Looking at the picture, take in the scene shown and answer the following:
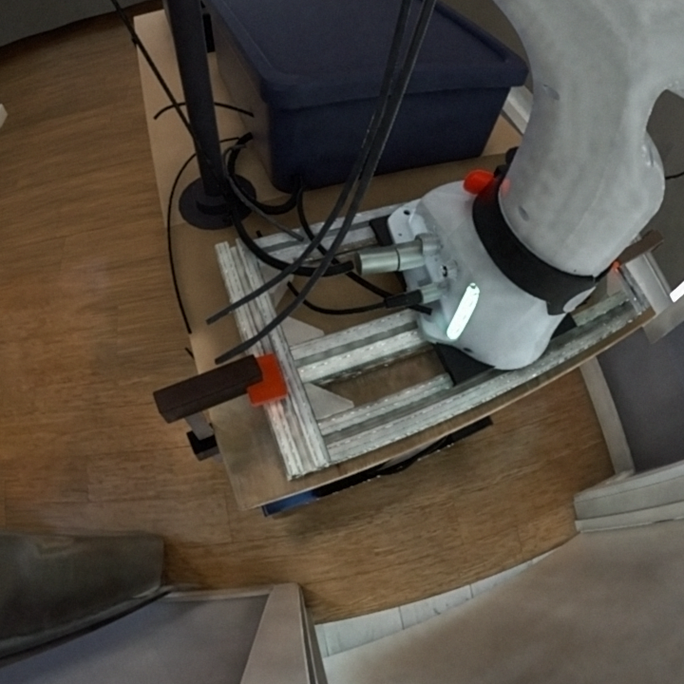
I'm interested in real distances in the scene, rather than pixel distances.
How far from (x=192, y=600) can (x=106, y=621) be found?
0.37 metres

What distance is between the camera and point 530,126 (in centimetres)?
23.2

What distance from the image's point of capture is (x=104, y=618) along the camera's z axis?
49.6 centimetres

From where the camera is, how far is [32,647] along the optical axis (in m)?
0.30

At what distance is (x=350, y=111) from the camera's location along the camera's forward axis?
1.385 feet

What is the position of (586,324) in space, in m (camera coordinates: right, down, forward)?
(0.295, -0.014, 0.448)

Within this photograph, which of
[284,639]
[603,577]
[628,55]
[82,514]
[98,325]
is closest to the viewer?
[628,55]

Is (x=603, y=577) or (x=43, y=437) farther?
(x=43, y=437)

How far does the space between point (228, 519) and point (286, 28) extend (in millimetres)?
1066

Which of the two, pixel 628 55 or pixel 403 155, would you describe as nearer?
pixel 628 55

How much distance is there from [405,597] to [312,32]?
1.21 meters

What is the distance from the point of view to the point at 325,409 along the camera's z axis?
363 millimetres

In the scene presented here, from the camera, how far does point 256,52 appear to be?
382mm

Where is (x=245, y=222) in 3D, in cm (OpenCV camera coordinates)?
(-11.6, -14.5, 48.7)

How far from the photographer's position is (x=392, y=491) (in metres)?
1.08

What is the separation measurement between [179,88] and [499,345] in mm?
665

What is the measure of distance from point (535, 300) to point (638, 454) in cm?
112.2

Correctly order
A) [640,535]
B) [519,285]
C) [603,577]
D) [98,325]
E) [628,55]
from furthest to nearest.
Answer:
[98,325] > [640,535] > [603,577] > [519,285] > [628,55]

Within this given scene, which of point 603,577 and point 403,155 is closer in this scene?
point 403,155

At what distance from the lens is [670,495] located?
2.378 ft

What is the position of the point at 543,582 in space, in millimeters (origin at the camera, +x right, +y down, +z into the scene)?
(493, 576, 817)

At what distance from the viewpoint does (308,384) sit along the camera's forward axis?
0.37 metres

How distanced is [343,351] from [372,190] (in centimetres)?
25.0
